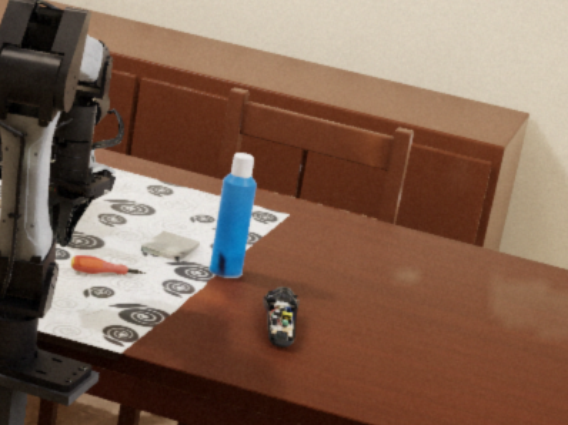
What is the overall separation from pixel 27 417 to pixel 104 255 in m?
1.266

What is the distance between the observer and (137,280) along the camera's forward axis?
192.8 cm

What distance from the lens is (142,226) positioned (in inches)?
84.74

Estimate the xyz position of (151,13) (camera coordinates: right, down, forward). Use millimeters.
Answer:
(-366, -553, 3556)

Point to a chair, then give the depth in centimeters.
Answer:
(398, 150), 257.7 centimeters

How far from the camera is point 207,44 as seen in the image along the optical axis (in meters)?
3.406

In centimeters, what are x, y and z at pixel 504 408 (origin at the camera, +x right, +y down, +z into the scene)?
(29.6, 26.4, 171.0)

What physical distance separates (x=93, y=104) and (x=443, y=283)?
712mm

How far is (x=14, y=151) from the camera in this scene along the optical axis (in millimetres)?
1477

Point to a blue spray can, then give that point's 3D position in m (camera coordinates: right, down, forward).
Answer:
(223, 246), at (-0.093, 0.052, 1.975)

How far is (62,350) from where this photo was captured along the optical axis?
171.0 cm

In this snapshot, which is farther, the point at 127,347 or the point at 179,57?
the point at 179,57

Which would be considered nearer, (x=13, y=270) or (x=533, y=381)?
(x=13, y=270)

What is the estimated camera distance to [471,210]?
2.923 metres

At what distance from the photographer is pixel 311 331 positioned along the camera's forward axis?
1.851 meters

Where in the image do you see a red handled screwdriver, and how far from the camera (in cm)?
(83, 264), 190.7 cm

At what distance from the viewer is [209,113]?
3068mm

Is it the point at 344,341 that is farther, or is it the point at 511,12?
the point at 511,12

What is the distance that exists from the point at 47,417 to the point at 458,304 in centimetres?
131.3

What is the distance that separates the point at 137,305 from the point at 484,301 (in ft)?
1.925
